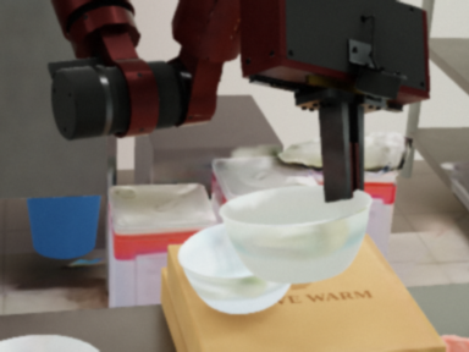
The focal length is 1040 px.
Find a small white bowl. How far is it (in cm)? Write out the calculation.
Location: (281, 229)
Opposite edges: (228, 234), (365, 234)
Size in the image = 365 - 228 = 137 px
Physical size ≈ 9.4 cm
Distance = focal length × physical size / size in the image = 1040 × 9.4 / 137 = 71.4 cm
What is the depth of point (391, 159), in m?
2.659
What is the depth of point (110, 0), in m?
1.001
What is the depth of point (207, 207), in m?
2.448
